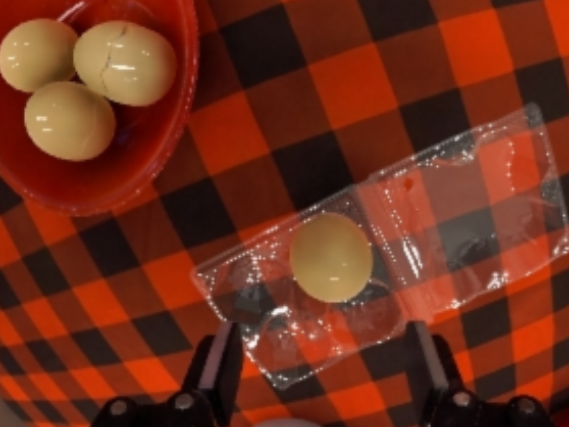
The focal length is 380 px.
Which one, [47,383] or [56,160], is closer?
[56,160]

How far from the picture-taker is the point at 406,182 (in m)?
0.223

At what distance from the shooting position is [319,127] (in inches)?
8.49

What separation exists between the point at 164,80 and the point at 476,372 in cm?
32.2

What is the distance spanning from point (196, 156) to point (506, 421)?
210 mm

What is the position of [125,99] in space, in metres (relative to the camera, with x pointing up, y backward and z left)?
(0.059, -0.182, 0.086)

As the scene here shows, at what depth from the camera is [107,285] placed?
27.3 centimetres

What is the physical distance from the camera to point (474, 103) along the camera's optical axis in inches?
7.90

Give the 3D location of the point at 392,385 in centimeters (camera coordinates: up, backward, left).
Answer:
(-14.5, -28.5, -8.7)

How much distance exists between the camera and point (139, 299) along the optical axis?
274mm

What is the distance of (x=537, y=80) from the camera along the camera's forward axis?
19.0cm

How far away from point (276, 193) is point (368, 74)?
3.56 inches

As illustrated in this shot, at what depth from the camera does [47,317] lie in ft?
0.975

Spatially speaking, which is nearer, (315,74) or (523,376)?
(315,74)

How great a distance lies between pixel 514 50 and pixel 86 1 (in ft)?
0.905

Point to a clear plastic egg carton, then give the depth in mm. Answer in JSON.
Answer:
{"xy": [466, 225], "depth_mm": 227}

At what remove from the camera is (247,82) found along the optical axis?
0.689ft

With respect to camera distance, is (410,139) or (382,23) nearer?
(382,23)
